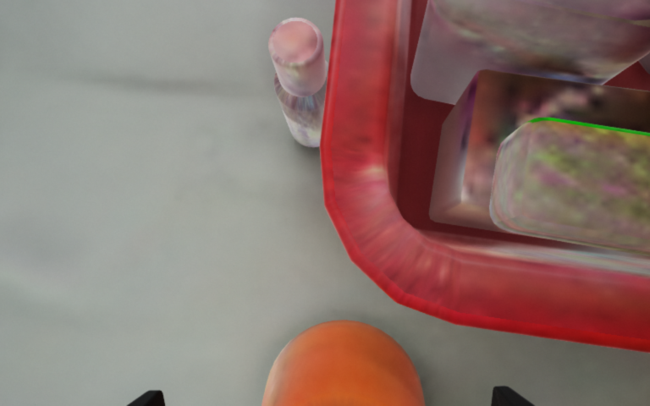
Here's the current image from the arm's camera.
to reach the small rounded box at (569, 202) do the jaws go right? True or false? True.
how far should the hand go to the side and up or down to be in front of point (495, 222)
Tell me briefly. You'd go 1.8 in to the right and 1.2 in up.
To center the gripper on point (570, 325), go left or right? Tell me briefly. Right.
Move the end effector until it points at point (619, 183) — how far in each direction, sideways and vertical? Tell me briefly. Shift 2.6 in to the right and 1.8 in up.
